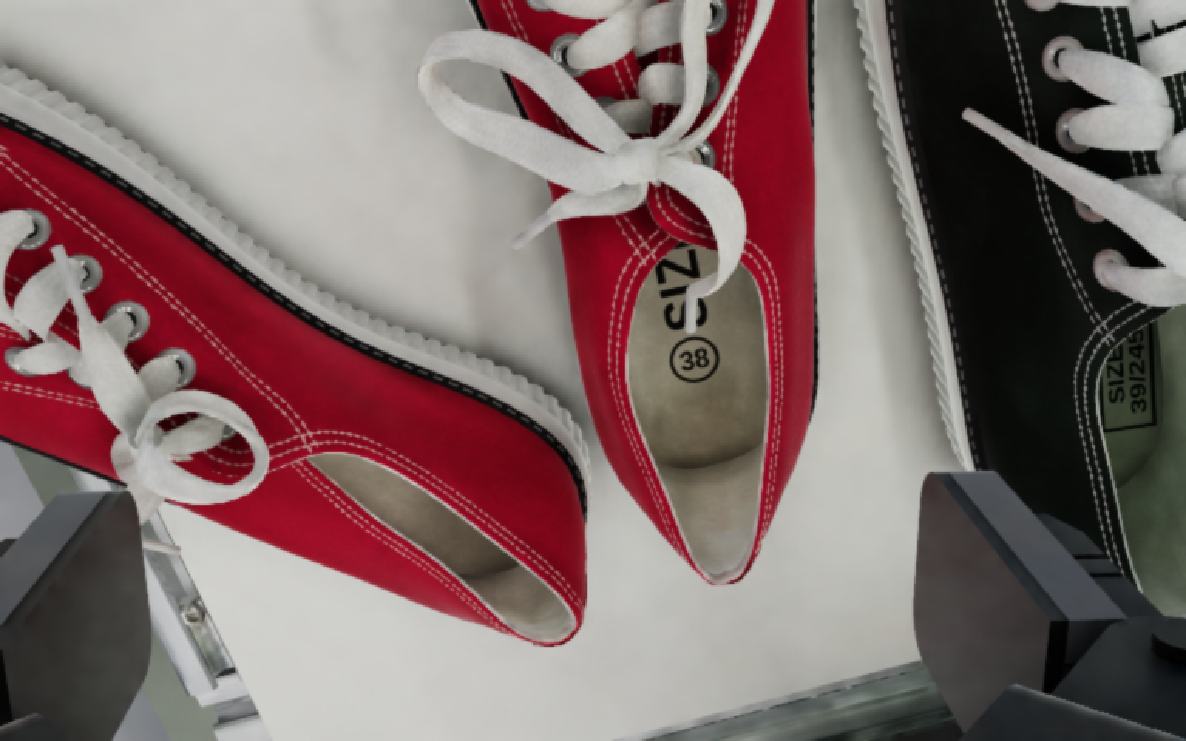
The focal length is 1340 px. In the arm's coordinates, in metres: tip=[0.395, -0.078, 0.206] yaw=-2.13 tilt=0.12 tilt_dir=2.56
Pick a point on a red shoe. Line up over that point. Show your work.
Red shoe: pixel (223, 332)
Where the gripper would land: (533, 167)
Error right in the picture ≈ -0.074 m
Error up in the picture ≈ -0.042 m
Picture right, in the arm's axes = (cos(yaw), sin(yaw)) = (cos(-2.13), sin(-2.13)) = (-0.531, -0.848)
Picture up, in the arm's axes = (-sin(yaw), cos(yaw)) = (0.848, -0.531)
Move = error right · picture right + error up · picture up = -0.074 · (-0.531, -0.848) + (-0.042) · (0.848, -0.531) = (0.004, 0.085) m
New position = tip + move = (0.395, -0.078) + (0.004, 0.085) = (0.399, 0.007) m
Distance to move = √(0.004² + 0.085²) = 0.085 m
Lined up to begin with (within 0.02 m)? 0.085 ≥ 0.02, so no
